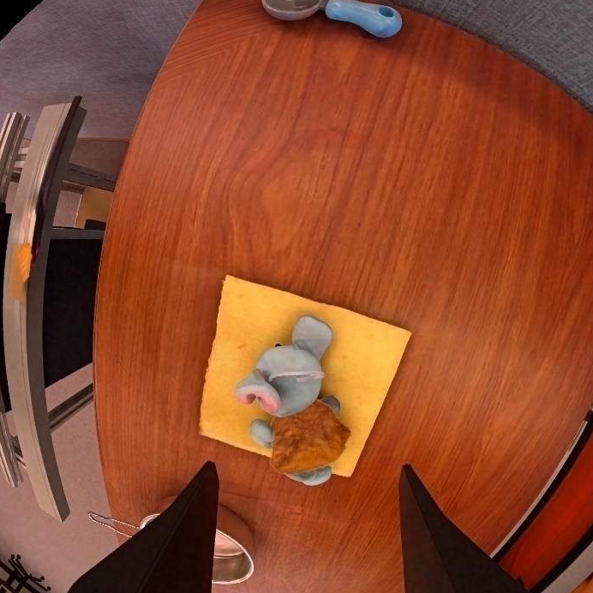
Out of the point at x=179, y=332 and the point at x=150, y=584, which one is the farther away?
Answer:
point at x=179, y=332
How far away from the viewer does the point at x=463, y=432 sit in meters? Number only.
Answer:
0.164
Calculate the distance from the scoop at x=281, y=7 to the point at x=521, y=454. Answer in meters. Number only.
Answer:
0.360
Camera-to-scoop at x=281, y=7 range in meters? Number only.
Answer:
0.135
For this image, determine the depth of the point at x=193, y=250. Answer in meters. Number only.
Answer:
0.164
